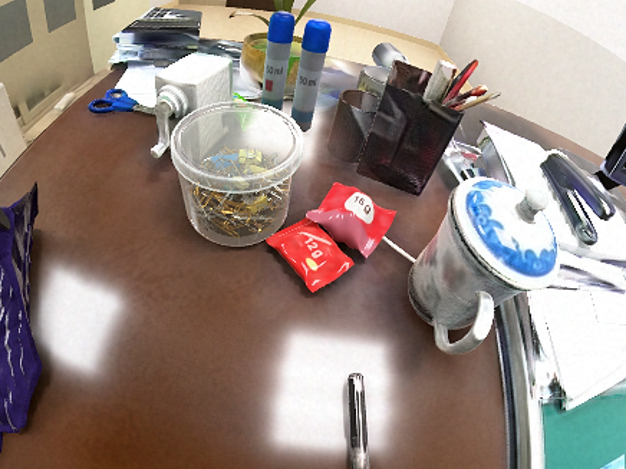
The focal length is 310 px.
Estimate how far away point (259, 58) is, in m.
0.37
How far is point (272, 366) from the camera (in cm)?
18.2
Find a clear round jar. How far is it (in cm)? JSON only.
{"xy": [266, 212], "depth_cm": 22.0}
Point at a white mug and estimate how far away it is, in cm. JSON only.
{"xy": [450, 287], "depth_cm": 17.5}
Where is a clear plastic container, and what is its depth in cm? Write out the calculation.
Position in the image: (247, 134)
Edge pixels: (171, 147), (304, 147)
Apparent size = 304 - 171 = 133 px
Actual size: about 9.3 cm
Depth = focal length * actual size / apparent size = 310 * 9.3 / 133 = 21.7 cm
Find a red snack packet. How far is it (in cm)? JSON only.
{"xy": [307, 243], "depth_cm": 23.6}
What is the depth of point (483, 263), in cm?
14.3
